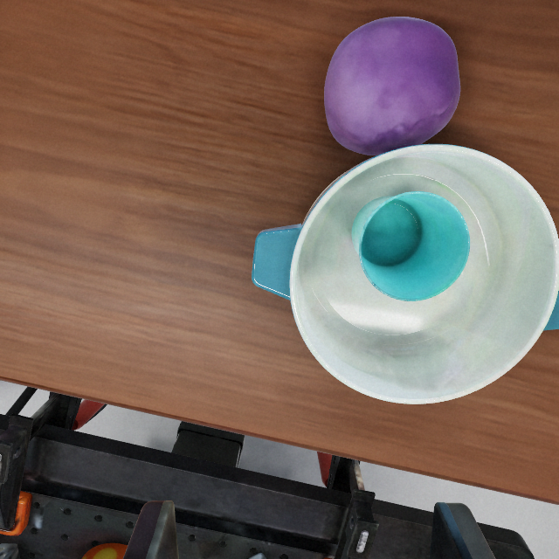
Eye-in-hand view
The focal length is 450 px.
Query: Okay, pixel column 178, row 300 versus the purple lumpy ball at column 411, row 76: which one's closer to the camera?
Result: purple lumpy ball at column 411, row 76
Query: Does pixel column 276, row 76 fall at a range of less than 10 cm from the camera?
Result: Nope
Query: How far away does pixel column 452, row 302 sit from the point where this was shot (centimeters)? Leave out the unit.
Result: 27.0
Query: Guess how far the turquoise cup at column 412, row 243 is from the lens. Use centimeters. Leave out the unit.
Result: 26.0
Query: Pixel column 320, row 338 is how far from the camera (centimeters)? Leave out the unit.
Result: 24.4
